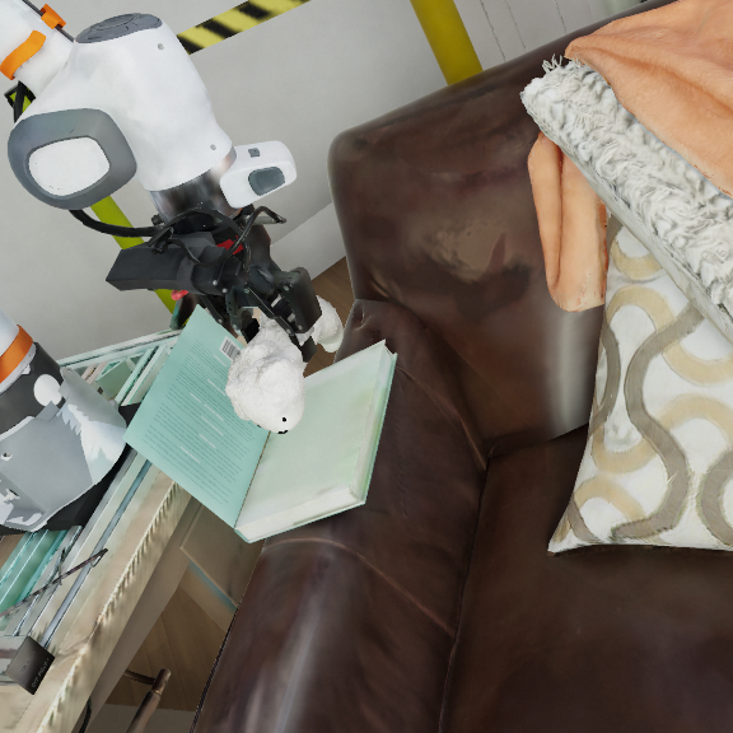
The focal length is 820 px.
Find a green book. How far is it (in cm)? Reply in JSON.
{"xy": [218, 443], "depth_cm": 92.3}
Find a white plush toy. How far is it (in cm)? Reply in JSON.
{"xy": [269, 364], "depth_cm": 78.4}
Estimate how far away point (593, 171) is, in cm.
72.1
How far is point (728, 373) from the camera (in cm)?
70.8
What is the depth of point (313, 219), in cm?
276.3
